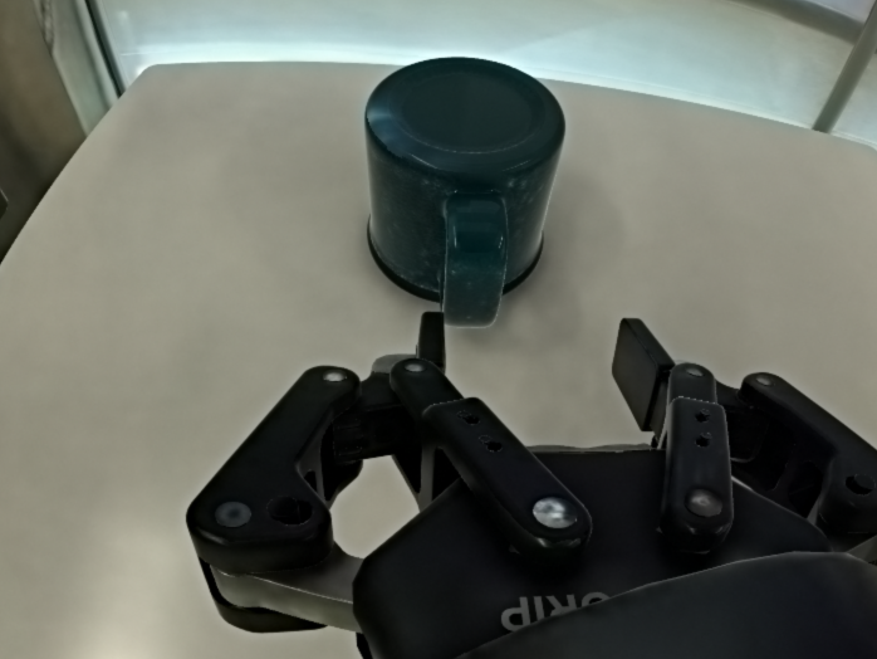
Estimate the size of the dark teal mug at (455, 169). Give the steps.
Real size ≈ 13.0 cm
Edge pixels: (430, 301), (477, 58)
Apparent size = √((477 − 430)² + (301 − 58)²) = 248 px
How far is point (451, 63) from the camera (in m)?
0.258
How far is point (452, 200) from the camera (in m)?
0.208
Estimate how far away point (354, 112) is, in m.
0.379
